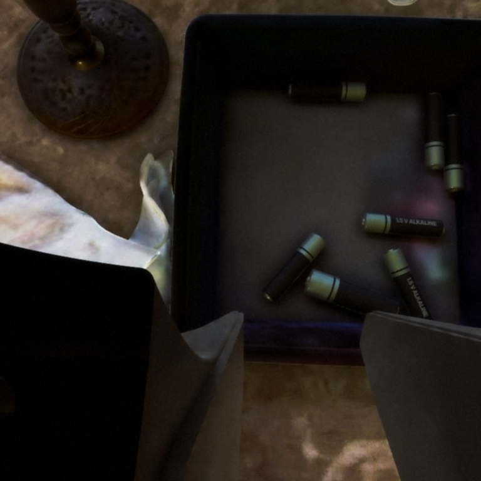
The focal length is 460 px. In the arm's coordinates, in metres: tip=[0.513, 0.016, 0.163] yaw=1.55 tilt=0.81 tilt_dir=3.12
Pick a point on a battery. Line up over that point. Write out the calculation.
Battery: at (332, 292)
Going straight down, the gripper lands at: (268, 318)
Gap right in the image ≈ 0.033 m
Gap up in the image ≈ 0.014 m
Image right, in the arm's axes = (cos(yaw), sin(yaw)) = (cos(1.55), sin(1.55)) = (0.021, 1.000)
Image up, in the arm's axes = (-sin(yaw), cos(yaw)) = (-1.000, 0.021)
Move = gap right × image right + gap up × image up = 0.033 × (0.021, 1.000) + 0.014 × (-1.000, 0.021) = (-0.013, 0.033) m
Goal = tip + move = (0.513, 0.016) + (-0.013, 0.033) = (0.500, 0.049) m
Length of the move = √((-0.013)² + 0.033²) = 0.035 m
Lined up already (within 0.02 m)? 0.035 ≥ 0.02, so no
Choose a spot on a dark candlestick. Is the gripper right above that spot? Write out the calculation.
Dark candlestick: at (58, 63)
Going straight down, the gripper lands at: (268, 318)
Gap right in the image ≈ -0.122 m
Gap up in the image ≈ 0.146 m
Image right, in the arm's axes = (cos(yaw), sin(yaw)) = (cos(1.55), sin(1.55)) = (0.021, 1.000)
Image up, in the arm's axes = (-sin(yaw), cos(yaw)) = (-1.000, 0.021)
Move = gap right × image right + gap up × image up = -0.122 × (0.021, 1.000) + 0.146 × (-1.000, 0.021) = (-0.149, -0.119) m
Goal = tip + move = (0.513, 0.016) + (-0.149, -0.119) = (0.364, -0.103) m
Length of the move = √((-0.149)² + (-0.119)²) = 0.191 m
Lined up (within 0.02 m)? 0.191 ≥ 0.02, so no
